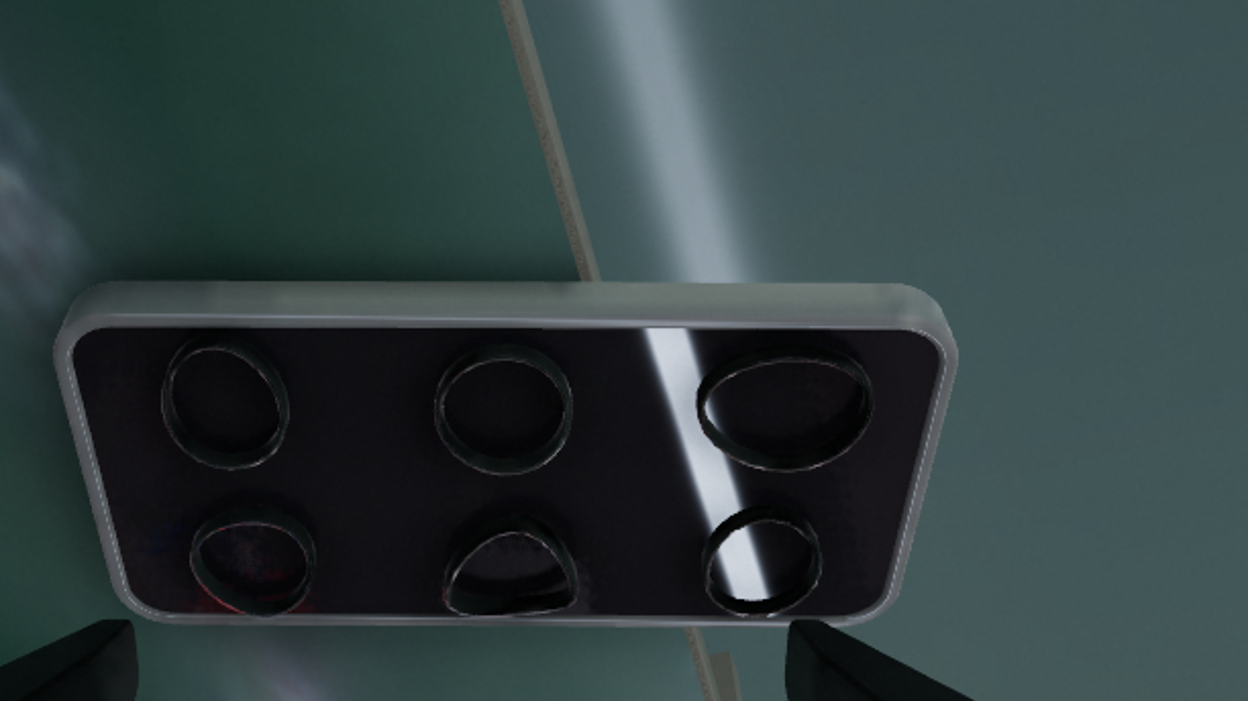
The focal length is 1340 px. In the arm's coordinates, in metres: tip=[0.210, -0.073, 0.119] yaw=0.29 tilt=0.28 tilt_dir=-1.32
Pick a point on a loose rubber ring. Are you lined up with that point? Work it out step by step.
Loose rubber ring: at (527, 357)
Where the gripper would land: (475, 328)
Offset right in the image ≈ 0.008 m
Offset up in the image ≈ -0.004 m
Image right, in the arm's axes = (cos(yaw), sin(yaw)) = (cos(0.29), sin(0.29)) = (0.958, 0.286)
Image up, in the arm's axes = (-sin(yaw), cos(yaw)) = (-0.286, 0.958)
Move = offset right * image right + offset up * image up = 0.008 * (0.958, 0.286) + (-0.004) * (-0.286, 0.958) = (0.009, -0.002) m
Goal = tip + move = (0.210, -0.073) + (0.009, -0.002) = (0.219, -0.075) m
Distance to move = sqrt(0.009^2 + (-0.002)^2) = 0.009 m
Lined up (within 0.02 m)? 0.009 < 0.02, so yes
